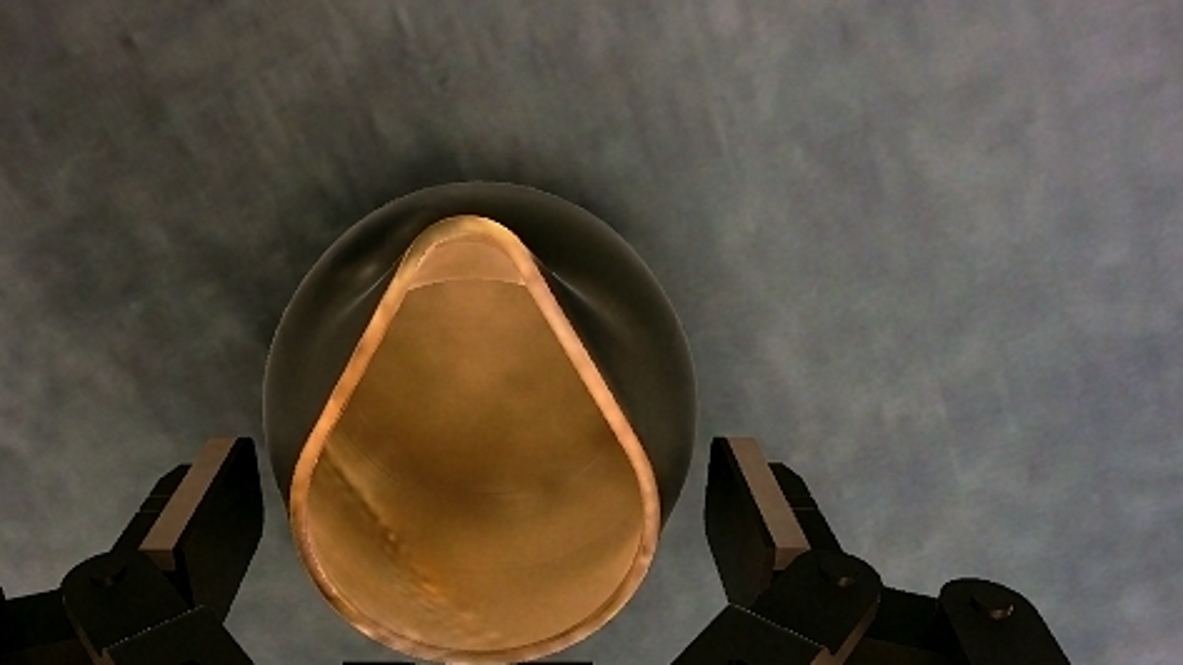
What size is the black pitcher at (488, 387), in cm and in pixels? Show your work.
True size ≈ 8.7 cm
Edges: (378, 642), (569, 202)
Size in the image = √((569 - 378)² + (642 - 202)²) = 480 px
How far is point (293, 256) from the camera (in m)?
0.20
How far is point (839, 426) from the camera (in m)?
0.22
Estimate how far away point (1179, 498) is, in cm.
22.5
